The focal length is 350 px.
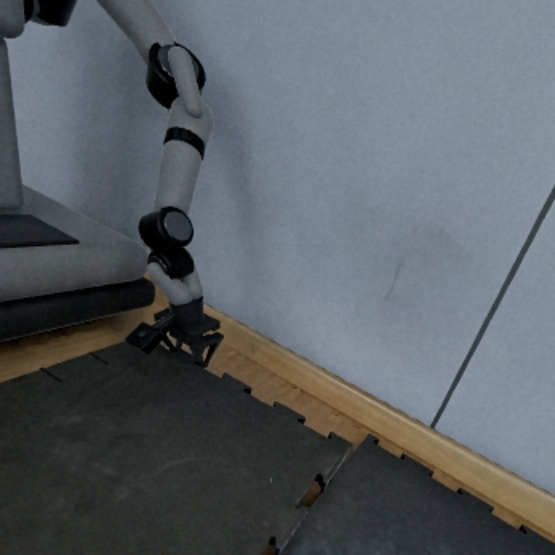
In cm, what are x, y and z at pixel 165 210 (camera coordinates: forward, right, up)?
(63.2, -15.1, 8.6)

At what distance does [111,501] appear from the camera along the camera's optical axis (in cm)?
42.7

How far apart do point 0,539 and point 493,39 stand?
32.96 inches

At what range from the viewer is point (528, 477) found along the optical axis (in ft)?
1.645

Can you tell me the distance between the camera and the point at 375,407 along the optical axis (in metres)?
0.671

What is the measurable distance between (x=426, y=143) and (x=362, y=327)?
1.119ft

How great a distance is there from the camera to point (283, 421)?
23.12 inches

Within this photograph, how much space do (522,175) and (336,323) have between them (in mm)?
416

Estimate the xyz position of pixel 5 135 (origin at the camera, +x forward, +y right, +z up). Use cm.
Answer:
(79.5, -43.7, 21.9)

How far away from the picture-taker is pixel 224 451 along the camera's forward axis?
0.512 meters

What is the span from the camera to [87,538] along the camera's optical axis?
38.4cm

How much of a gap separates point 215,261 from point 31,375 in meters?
0.412

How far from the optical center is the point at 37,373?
632mm

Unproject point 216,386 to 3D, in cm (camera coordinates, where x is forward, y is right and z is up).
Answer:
(65.7, -9.3, -21.2)

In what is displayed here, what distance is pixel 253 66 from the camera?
2.505 ft

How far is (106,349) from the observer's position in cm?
72.0
